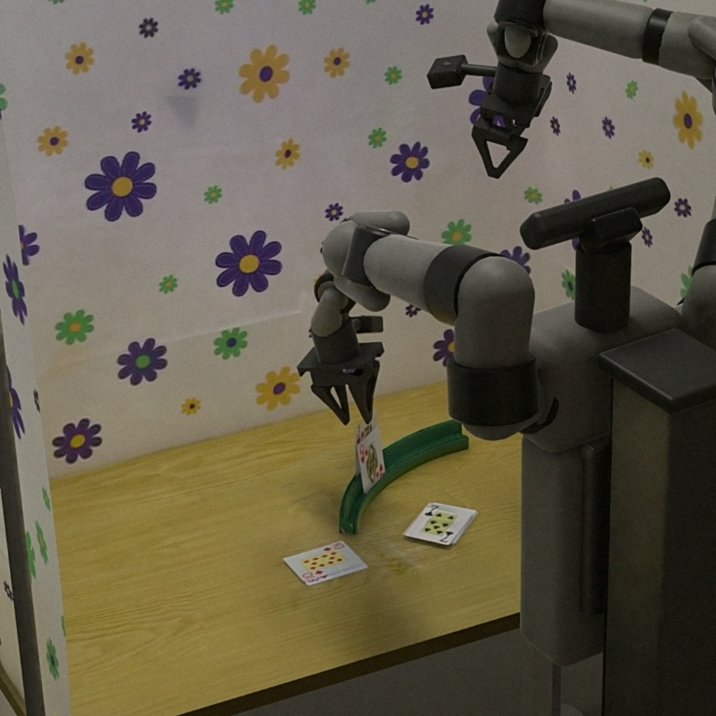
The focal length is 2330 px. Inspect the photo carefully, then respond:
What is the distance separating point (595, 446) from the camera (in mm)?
2520

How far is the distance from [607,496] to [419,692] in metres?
1.527

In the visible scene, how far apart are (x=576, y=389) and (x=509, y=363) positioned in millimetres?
100

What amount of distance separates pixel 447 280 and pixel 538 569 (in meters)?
0.386

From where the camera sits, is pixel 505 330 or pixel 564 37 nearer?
pixel 505 330

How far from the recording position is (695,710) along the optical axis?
8.498 feet

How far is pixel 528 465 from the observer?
2586mm

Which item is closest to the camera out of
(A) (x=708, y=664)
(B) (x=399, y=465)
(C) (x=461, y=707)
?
(A) (x=708, y=664)

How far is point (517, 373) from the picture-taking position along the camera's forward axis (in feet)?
7.992

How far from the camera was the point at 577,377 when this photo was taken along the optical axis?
8.175 ft

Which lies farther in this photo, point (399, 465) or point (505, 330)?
point (399, 465)

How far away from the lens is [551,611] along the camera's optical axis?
2.631 metres

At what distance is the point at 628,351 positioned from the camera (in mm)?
2467

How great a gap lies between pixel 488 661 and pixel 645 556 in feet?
5.299

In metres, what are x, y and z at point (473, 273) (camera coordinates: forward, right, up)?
(2.420, 0.120, 0.088)

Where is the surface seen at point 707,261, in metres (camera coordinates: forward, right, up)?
(2.490, 0.374, 0.103)

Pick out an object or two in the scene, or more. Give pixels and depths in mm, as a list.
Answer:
- green curved card rack (351, 514): 3078 mm

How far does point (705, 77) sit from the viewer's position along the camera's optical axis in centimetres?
264.4
